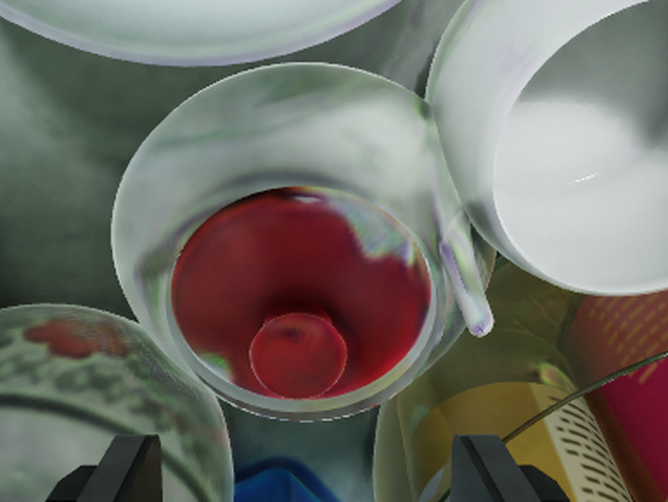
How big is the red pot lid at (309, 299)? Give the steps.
Actual size ≈ 7.9 cm
Edge pixels: (166, 299), (435, 299)
Apparent size = 435 - 166 = 269 px
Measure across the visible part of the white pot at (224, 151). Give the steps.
Actual size ≈ 11.6 cm
Edge pixels: (223, 79), (371, 408)
Apparent size = √((371 - 223)² + (408 - 79)²) = 361 px
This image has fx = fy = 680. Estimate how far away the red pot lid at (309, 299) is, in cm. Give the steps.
Distance from the camera = focal length × actual size / apparent size = 680 × 7.9 / 269 = 20.0 cm
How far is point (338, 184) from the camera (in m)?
0.191
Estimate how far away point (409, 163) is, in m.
0.200
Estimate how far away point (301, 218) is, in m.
0.183
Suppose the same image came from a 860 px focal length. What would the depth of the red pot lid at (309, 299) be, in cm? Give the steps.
Distance from the camera = focal length × actual size / apparent size = 860 × 7.9 / 269 = 25.3 cm
